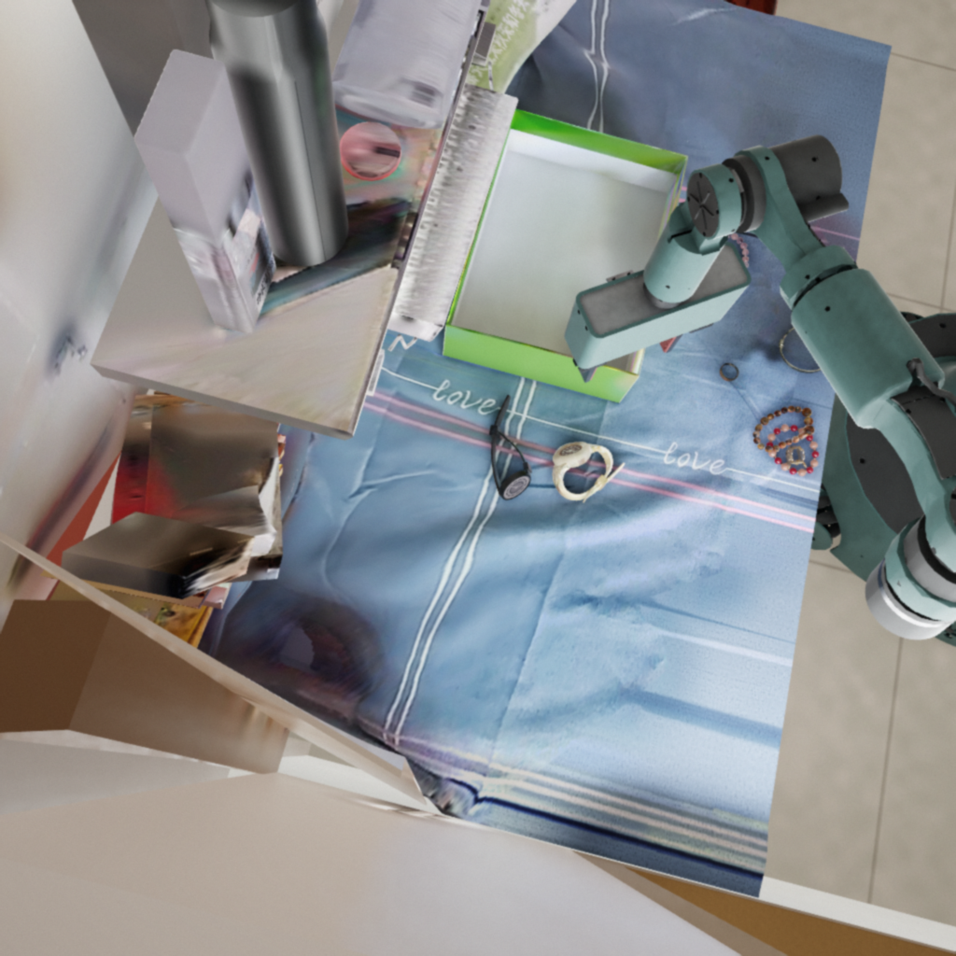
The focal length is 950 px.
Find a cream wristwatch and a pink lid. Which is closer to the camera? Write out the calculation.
Cream wristwatch: pixel (569, 458), depth ≈ 98.8 cm
Pink lid: pixel (378, 152), depth ≈ 81.4 cm
Depths: 81.4 < 98.8
Closer: pink lid
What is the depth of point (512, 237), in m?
1.092
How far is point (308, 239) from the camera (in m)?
0.747
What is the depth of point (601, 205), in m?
1.112
